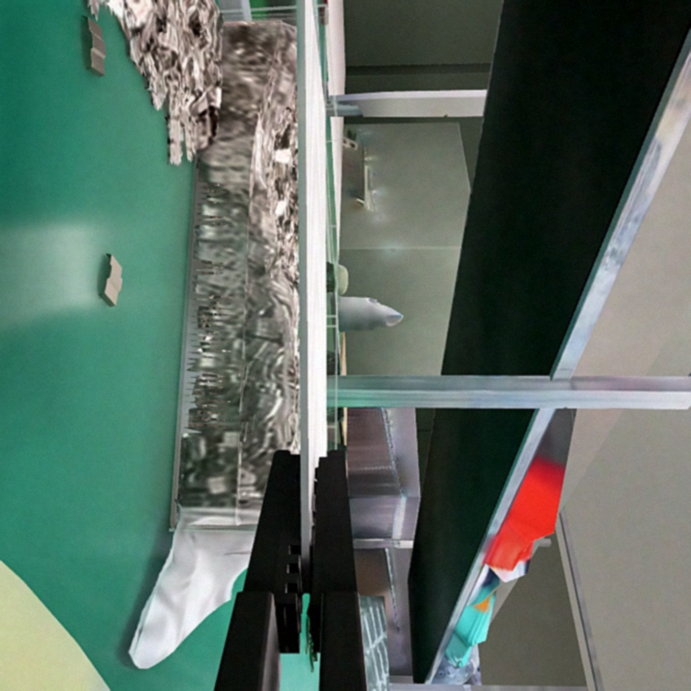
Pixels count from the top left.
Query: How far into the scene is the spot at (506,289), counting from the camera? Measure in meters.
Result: 1.01 m
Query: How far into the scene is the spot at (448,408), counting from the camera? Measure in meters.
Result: 1.70 m
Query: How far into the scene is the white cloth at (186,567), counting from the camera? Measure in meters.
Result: 0.29 m
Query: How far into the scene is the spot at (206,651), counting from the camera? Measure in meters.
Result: 0.36 m
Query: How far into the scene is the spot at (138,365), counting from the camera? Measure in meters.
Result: 0.26 m
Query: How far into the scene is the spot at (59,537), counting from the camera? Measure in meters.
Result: 0.19 m
